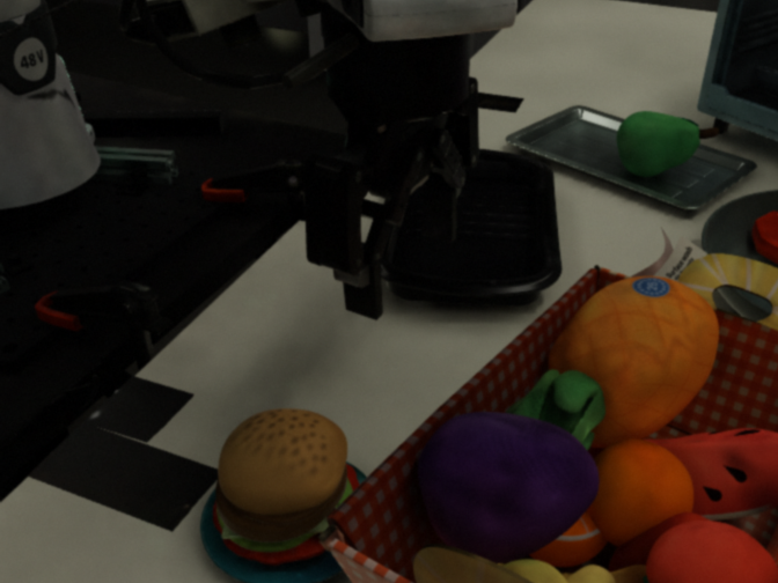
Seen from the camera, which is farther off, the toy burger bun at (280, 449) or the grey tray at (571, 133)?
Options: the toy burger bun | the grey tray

the grey tray

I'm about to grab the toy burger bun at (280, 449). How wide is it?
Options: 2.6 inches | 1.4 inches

2.6 inches

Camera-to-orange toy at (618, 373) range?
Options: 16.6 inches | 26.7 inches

16.6 inches

